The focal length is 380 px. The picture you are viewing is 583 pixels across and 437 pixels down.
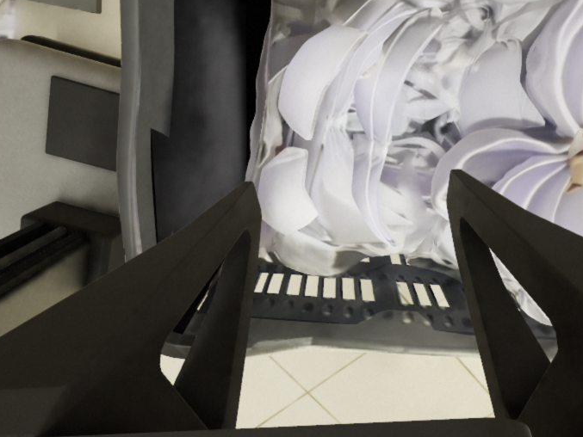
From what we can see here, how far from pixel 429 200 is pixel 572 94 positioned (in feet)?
0.549

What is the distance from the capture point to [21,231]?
2.325ft

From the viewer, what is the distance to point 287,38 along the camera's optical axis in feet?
1.244

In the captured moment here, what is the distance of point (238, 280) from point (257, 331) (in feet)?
0.833

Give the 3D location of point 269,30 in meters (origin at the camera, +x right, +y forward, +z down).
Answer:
(-0.021, 0.382, -0.195)

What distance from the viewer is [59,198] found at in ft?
2.720

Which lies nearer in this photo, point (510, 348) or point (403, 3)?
point (510, 348)

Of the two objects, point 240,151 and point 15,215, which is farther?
point 15,215

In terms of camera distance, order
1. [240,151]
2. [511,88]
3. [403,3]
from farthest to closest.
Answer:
[240,151], [403,3], [511,88]

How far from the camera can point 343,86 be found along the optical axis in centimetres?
35.4

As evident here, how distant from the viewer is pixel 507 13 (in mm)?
310

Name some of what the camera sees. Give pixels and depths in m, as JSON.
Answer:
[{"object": "pale lavender curved fabric", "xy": [375, 101], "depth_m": 0.332}]

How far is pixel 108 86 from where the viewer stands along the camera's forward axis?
73.2 centimetres

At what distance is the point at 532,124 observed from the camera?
12.42 inches

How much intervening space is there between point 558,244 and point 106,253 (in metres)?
0.797

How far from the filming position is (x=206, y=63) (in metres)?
0.379

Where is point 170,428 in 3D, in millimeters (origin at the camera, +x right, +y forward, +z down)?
(-19, 73, 35)

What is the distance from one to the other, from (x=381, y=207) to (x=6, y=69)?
748 mm
